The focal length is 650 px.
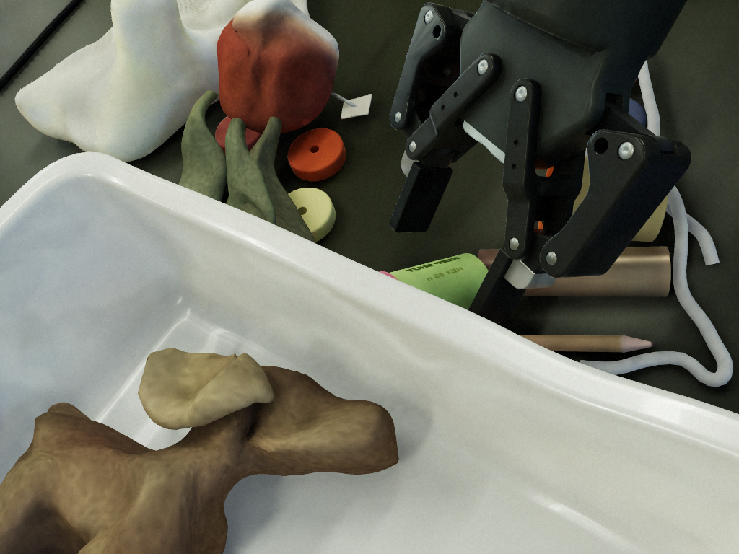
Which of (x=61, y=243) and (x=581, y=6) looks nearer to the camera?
(x=581, y=6)

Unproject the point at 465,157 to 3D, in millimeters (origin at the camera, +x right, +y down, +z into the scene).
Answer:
(58, -73, 396)

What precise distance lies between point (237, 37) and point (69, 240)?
14.9 centimetres

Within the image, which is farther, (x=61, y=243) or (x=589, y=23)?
(x=61, y=243)

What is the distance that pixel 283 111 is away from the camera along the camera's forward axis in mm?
390

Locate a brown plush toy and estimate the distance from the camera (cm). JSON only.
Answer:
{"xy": [134, 488], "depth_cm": 26.8}

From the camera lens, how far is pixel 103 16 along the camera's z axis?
22.58 inches

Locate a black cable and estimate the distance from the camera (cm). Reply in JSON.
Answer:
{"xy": [24, 55], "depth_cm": 55.8}

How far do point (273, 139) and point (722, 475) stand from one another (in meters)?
0.293

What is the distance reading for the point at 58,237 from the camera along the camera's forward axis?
1.057 ft

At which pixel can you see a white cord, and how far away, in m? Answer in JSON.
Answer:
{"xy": [678, 205], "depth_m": 0.325}

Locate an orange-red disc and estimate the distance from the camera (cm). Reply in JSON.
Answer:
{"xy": [304, 156], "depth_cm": 41.2}

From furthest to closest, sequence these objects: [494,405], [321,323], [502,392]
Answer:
[321,323], [494,405], [502,392]

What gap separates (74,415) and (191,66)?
0.773ft

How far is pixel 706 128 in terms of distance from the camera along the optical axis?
0.367m

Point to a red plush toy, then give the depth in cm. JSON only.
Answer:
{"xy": [291, 80], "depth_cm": 38.4}

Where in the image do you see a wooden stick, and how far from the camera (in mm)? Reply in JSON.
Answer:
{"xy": [582, 346], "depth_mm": 310}

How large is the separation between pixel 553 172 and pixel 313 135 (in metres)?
0.193

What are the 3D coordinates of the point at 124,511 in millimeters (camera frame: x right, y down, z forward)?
(-100, 96, 266)

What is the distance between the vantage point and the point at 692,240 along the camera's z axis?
1.094ft

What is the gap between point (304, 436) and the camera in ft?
0.883

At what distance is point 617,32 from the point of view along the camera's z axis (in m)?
0.218

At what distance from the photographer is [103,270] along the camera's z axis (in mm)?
350
